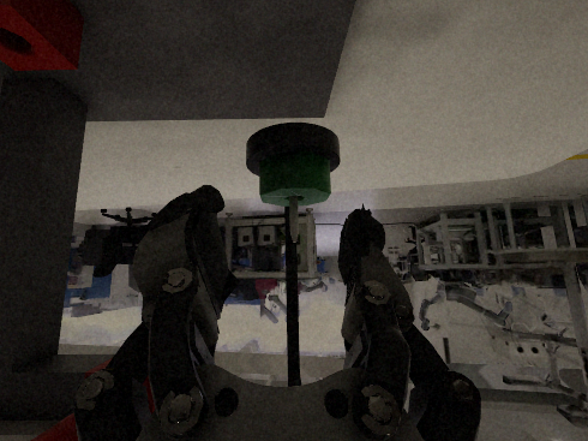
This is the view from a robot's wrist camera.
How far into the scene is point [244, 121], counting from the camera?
About 246 millimetres.
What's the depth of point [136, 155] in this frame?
About 309 millimetres.
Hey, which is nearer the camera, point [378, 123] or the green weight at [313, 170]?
The green weight at [313, 170].
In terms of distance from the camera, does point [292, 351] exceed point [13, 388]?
Yep.
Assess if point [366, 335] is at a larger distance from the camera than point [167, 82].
Nope.
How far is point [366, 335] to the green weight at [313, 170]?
About 85 millimetres.
